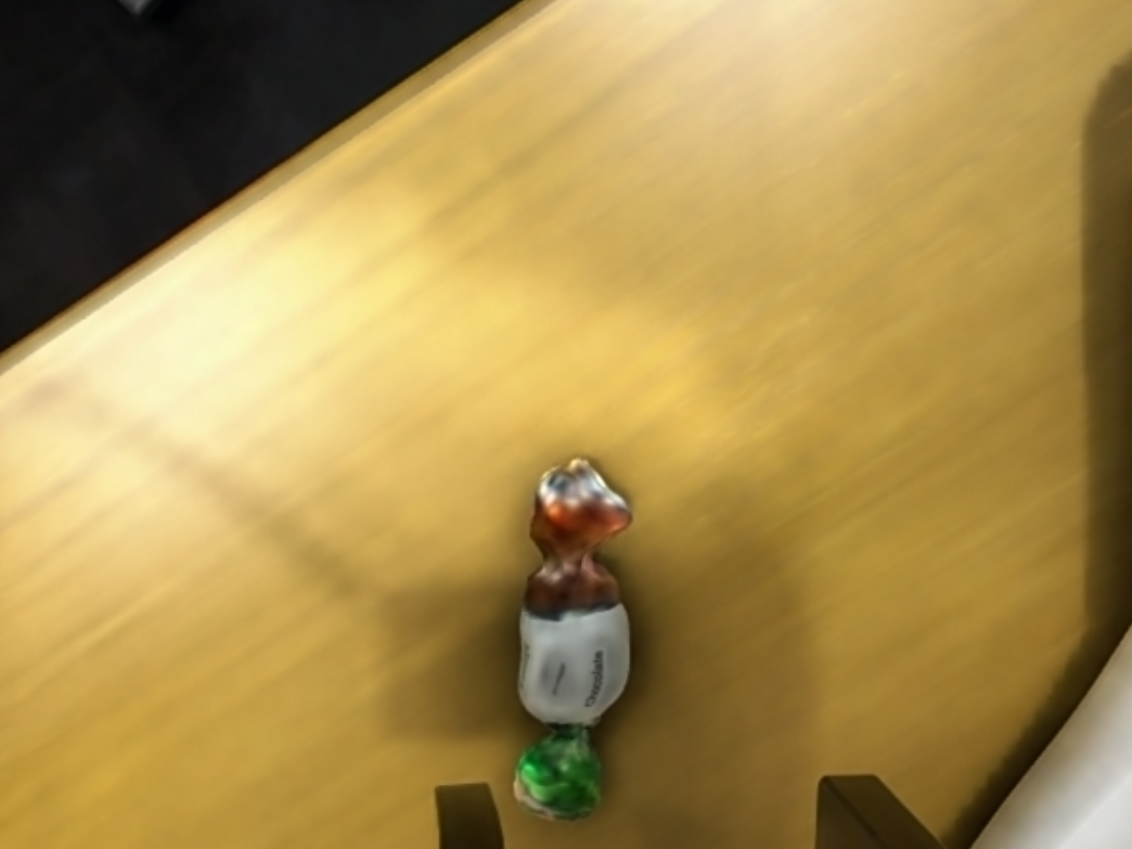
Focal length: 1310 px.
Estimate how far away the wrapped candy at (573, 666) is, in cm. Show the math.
Actual span ~ 6.8 cm
Edges: (568, 820), (581, 458)
Span in the image = sqrt((581 - 568)**2 + (820 - 458)**2) = 362 px
Distance = focal length * actual span / span in the image = 1310 * 6.8 / 362 = 24.6 cm
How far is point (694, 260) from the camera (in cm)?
22.9
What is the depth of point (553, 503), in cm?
22.6
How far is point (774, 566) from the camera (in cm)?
24.0
